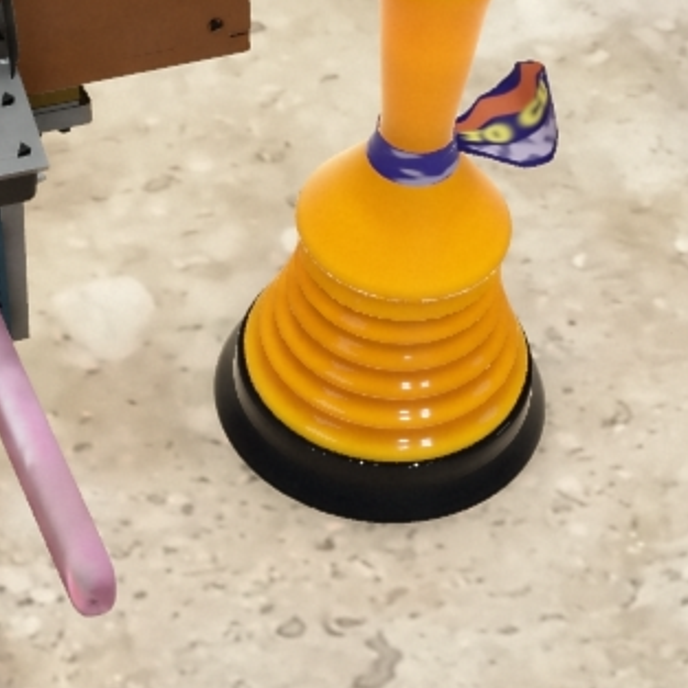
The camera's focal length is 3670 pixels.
How far off is the spot at pixel x=530, y=159 from whoever took this picture (mm)?
1025mm
Estimate the distance that separates the pink brush handle seen at x=25, y=429 and the yellow-orange plunger seen at x=344, y=390. (in mm)
128mm
How much distance separates the camera from the yellow-orange plunger seen at x=344, y=390 (mm)?
1052mm
distance camera the pink brush handle seen at x=25, y=429
(in mm)
954mm
The spot at pixel x=308, y=350 to the spot at pixel x=365, y=190, how far (mm)?
58mm
